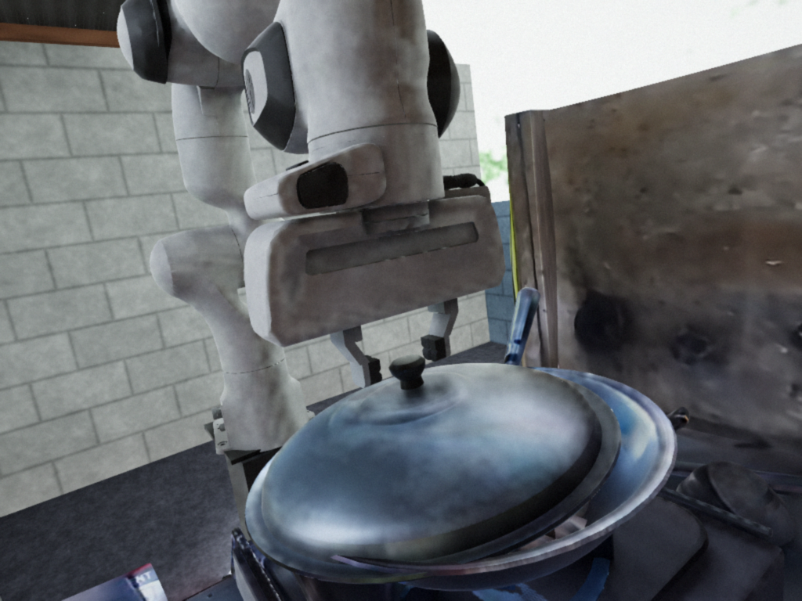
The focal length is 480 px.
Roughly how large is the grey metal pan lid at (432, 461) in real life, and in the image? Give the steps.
Real span ≈ 26.3 cm
Endpoints: (245, 521), (608, 406)
Span in pixels = √((608 - 245)² + (521 - 406)²) = 381 px
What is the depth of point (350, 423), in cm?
33.4
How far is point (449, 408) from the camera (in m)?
0.32
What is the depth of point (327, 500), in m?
0.27
